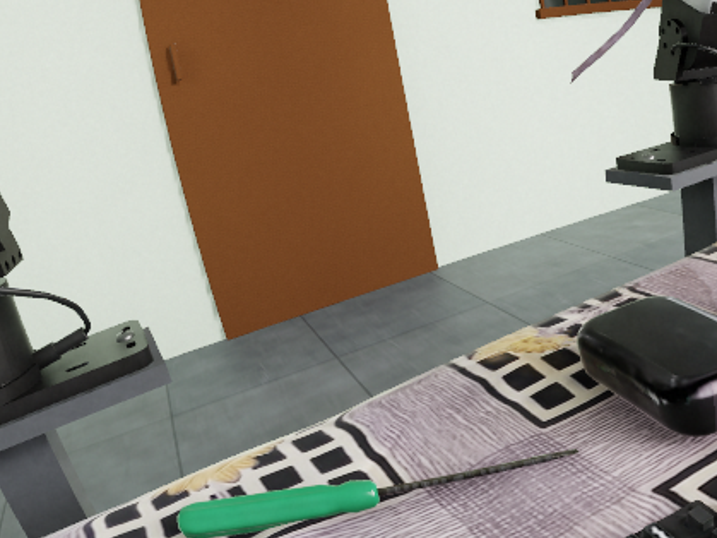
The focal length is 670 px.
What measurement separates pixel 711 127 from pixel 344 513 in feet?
1.632

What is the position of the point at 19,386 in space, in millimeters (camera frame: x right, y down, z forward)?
(-192, 62, 339)

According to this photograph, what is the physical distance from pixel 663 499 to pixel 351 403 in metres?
1.644

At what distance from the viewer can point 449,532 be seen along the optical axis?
207 millimetres

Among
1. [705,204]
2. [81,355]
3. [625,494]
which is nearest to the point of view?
[625,494]

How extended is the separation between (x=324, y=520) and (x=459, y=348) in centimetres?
178.2

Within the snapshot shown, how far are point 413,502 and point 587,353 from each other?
0.318ft

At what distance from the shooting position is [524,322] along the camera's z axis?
2.033 m

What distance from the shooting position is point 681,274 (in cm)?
35.6

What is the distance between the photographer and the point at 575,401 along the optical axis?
26.5cm

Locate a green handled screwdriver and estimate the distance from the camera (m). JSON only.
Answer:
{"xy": [312, 506], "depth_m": 0.224}

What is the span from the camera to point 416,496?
0.758 feet

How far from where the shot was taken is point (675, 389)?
0.211m

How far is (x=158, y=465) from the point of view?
1.714 m

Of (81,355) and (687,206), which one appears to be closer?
(81,355)

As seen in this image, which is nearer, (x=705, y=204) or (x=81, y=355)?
(x=81, y=355)

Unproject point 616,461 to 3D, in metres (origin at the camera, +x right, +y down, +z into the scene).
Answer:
(0.092, 0.070, 0.219)

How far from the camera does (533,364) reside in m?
0.296
